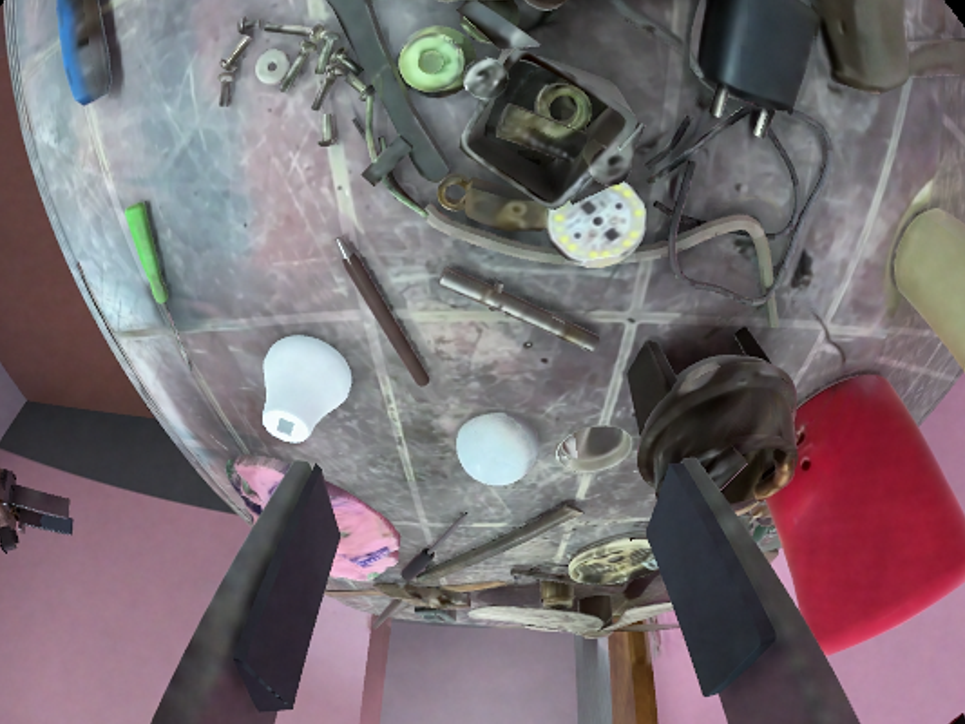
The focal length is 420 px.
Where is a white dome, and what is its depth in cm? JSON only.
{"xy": [482, 446], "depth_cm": 26.3}
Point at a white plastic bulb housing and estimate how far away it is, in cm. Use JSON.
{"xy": [306, 371], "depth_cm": 22.2}
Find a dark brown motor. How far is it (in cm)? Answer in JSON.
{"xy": [701, 413], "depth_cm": 17.6}
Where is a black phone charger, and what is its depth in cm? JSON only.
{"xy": [748, 37], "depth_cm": 9.1}
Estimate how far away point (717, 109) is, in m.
0.119
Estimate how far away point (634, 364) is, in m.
0.235
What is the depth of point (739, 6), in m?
0.086
